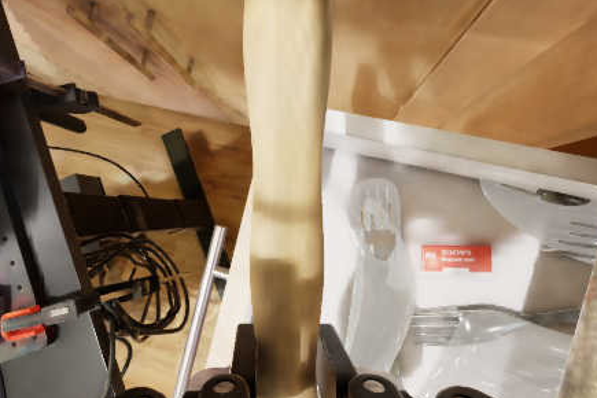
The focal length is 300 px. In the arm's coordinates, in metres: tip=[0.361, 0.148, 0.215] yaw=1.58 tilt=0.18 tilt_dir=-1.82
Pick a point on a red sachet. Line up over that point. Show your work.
Red sachet: pixel (449, 265)
Where the gripper would land: (302, 269)
Error right in the image ≈ 0.118 m
Error up in the image ≈ 0.009 m
Image right, in the arm's axes = (cos(yaw), sin(yaw)) = (cos(1.58), sin(1.58)) = (-0.009, 1.000)
Image up, in the arm's axes = (-sin(yaw), cos(yaw)) = (-1.000, -0.009)
Move = error right × image right + error up × image up = 0.118 × (-0.009, 1.000) + 0.009 × (-1.000, -0.009) = (-0.010, 0.118) m
New position = tip + move = (0.361, 0.148) + (-0.010, 0.118) = (0.351, 0.266) m
Length of the move = √((-0.010)² + 0.118²) = 0.118 m
Lined up to begin with (within 0.02 m)? 0.118 ≥ 0.02, so no
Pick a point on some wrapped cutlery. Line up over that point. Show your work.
Wrapped cutlery: pixel (553, 220)
Where the gripper would land: (302, 269)
Error right in the image ≈ 0.191 m
Error up in the image ≈ 0.046 m
Image right, in the arm's axes = (cos(yaw), sin(yaw)) = (cos(1.58), sin(1.58)) = (-0.009, 1.000)
Image up, in the arm's axes = (-sin(yaw), cos(yaw)) = (-1.000, -0.009)
Move = error right × image right + error up × image up = 0.191 × (-0.009, 1.000) + 0.046 × (-1.000, -0.009) = (-0.048, 0.191) m
New position = tip + move = (0.361, 0.148) + (-0.048, 0.191) = (0.313, 0.339) m
Length of the move = √((-0.048)² + 0.191²) = 0.197 m
Lined up to begin with (within 0.02 m)? 0.197 ≥ 0.02, so no
